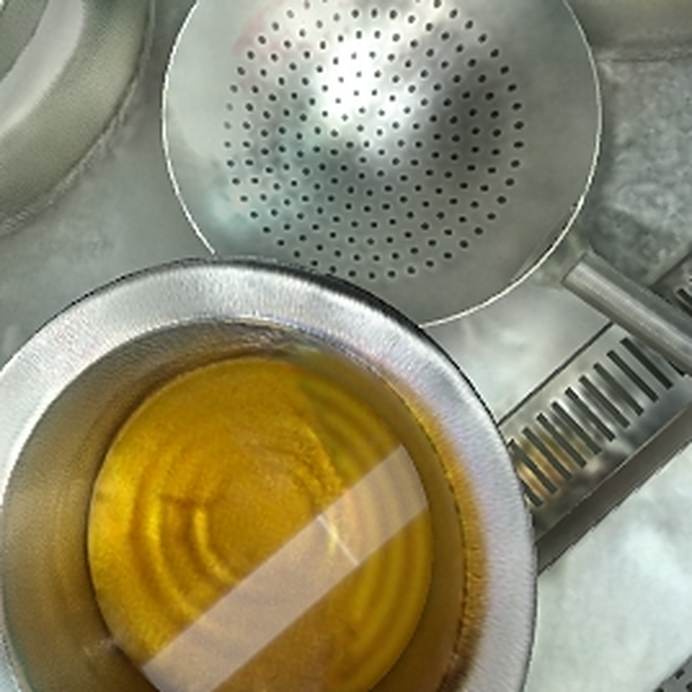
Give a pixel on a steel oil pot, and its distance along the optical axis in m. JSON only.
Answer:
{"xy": [339, 659], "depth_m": 0.483}

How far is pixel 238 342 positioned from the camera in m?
0.455

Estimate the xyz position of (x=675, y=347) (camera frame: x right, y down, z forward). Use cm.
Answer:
(17.5, -0.1, 46.9)

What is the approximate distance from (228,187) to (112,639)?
27.9 centimetres

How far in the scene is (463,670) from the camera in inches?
14.76

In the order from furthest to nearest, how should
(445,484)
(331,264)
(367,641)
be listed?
(331,264)
(367,641)
(445,484)

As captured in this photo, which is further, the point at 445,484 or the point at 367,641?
the point at 367,641

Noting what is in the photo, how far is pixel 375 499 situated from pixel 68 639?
18.4 cm

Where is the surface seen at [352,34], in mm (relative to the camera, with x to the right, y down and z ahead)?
(4, -212, 544)

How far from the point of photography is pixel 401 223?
0.555 m

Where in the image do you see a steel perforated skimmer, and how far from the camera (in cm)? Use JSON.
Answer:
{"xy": [440, 187], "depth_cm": 55.8}

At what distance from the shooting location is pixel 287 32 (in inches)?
20.86

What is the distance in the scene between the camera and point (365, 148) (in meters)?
0.568

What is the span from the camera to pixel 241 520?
1.629 feet

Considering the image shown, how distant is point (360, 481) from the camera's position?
0.497 meters

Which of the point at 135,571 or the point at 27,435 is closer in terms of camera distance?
the point at 27,435

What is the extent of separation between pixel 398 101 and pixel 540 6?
11.1cm

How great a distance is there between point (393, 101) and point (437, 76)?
0.111ft

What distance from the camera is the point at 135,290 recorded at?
0.401m
